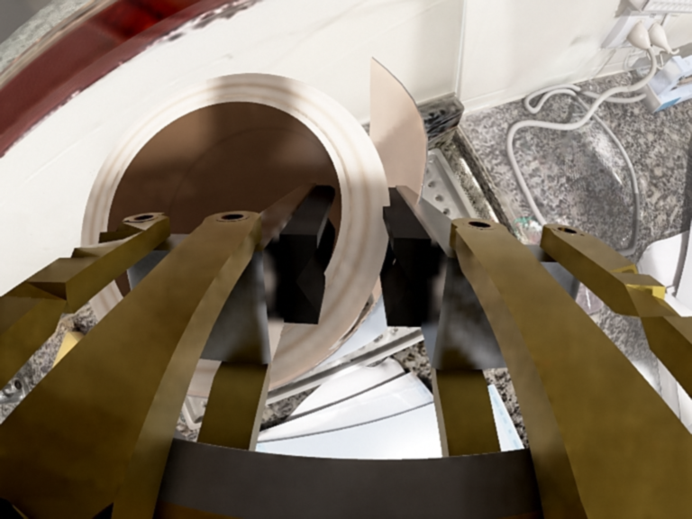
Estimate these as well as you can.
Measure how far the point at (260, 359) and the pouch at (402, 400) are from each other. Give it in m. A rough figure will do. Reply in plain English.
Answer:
As the crow flies, the point at (260, 359) to the pouch at (402, 400) is 0.29 m.
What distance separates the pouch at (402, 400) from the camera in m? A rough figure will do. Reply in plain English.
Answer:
The depth of the pouch at (402, 400) is 0.32 m.
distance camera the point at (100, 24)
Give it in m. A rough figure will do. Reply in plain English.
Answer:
Looking through the camera, the point at (100, 24) is about 0.13 m away.
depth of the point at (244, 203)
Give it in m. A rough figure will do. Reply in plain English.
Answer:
The point at (244, 203) is at a depth of 0.19 m.
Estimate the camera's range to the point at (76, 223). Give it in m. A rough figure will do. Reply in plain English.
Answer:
The distance from the camera to the point at (76, 223) is 0.24 m.
